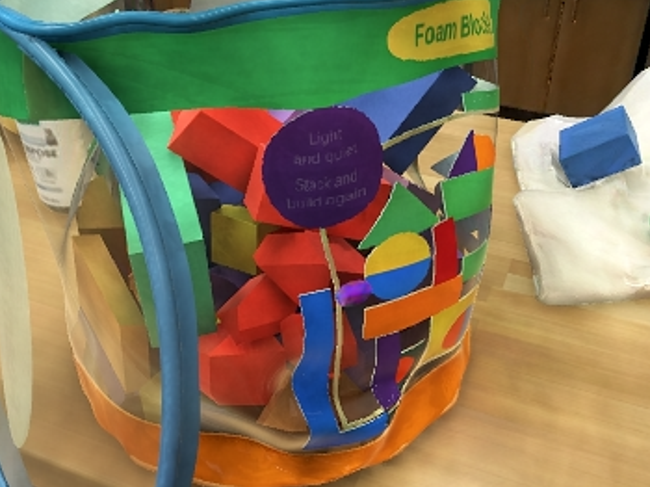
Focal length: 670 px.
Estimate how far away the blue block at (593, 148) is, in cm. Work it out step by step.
Real size ≈ 8.4 cm
Opposite edges: (559, 161), (636, 132)
Size in pixels = √((636 - 559)² + (161 - 132)²) = 82 px
Distance = focal length · real size / size in pixels = 670 · 8.4 / 82 = 68.6 cm
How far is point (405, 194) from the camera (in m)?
0.334
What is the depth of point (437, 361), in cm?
43.0
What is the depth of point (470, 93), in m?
0.354
